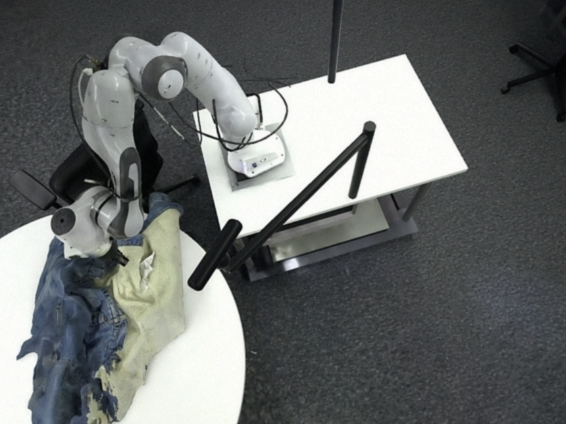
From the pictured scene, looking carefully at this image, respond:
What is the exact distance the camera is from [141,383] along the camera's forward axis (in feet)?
4.164

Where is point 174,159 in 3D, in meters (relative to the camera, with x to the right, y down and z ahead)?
(-0.685, -0.333, 2.468)

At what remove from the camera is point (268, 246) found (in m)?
2.111

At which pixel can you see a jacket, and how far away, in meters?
[88, 388], 1.182 meters

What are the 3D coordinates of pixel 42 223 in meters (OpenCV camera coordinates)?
(-0.940, 0.044, 1.527)

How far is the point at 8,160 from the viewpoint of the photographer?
2.540m

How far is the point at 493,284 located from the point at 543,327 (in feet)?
0.975

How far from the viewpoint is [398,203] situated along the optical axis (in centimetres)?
216.4

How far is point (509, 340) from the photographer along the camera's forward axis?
6.369 feet

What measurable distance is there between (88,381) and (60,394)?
0.080 m

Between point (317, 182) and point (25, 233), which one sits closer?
point (317, 182)

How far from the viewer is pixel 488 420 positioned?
1.811 m

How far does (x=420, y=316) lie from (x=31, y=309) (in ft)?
5.688

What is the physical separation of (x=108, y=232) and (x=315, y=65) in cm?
211.3

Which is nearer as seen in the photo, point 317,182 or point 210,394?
point 317,182

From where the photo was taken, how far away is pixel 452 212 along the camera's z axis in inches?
87.56

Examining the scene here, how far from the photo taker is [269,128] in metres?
1.586

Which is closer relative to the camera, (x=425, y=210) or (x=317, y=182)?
(x=317, y=182)
